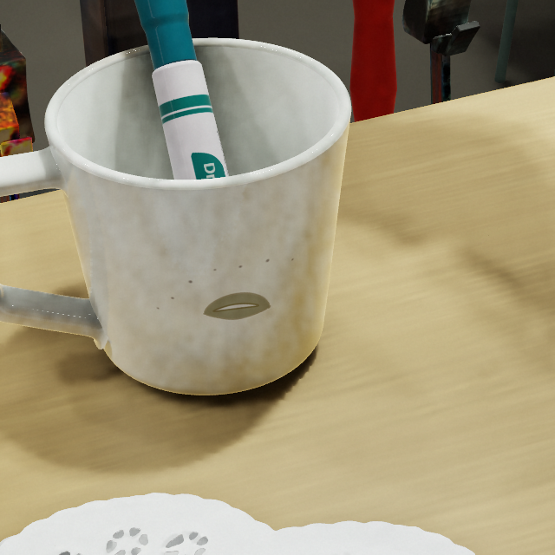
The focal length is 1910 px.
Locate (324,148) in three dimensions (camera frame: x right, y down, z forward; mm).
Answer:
(14, -39, 570)

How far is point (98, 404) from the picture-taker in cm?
61.5

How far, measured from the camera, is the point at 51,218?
0.712 meters

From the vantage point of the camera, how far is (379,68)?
939 millimetres

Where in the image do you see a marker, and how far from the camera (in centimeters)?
(183, 99), 61.2 centimeters

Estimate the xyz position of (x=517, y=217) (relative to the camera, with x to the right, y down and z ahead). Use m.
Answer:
(0.088, -0.022, 0.703)

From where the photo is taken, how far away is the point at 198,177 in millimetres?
609

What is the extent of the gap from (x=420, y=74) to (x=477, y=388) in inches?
71.18

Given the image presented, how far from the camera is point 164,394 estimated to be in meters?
0.619

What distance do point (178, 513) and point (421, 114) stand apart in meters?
0.267

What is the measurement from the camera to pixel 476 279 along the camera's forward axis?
2.196 feet

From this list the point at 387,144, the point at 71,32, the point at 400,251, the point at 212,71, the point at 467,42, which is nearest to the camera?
the point at 212,71

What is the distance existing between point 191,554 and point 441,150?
0.836 feet

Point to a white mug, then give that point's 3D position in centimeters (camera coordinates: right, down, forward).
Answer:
(156, 251), at (-3.6, -0.8, 57.2)

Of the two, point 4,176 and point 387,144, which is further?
point 387,144

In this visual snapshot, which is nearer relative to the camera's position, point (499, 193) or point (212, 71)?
point (212, 71)

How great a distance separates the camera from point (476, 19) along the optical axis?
2.524 metres

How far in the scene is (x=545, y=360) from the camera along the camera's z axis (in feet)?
2.062

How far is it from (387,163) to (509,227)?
0.065m
